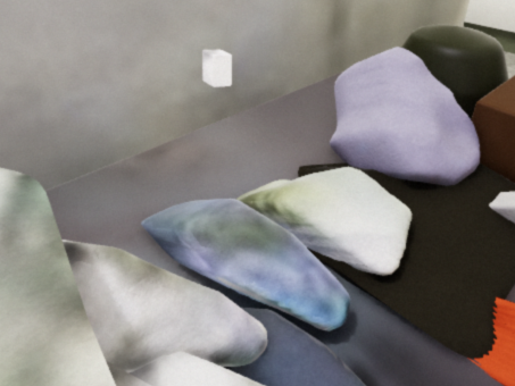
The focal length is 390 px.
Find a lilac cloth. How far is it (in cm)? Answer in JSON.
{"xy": [426, 119], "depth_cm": 34.6}
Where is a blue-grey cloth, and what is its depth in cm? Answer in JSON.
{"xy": [210, 231], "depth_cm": 25.3}
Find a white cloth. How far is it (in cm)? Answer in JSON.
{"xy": [349, 207], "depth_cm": 28.6}
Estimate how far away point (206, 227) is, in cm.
25.5
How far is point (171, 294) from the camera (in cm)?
17.8
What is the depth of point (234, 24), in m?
0.486
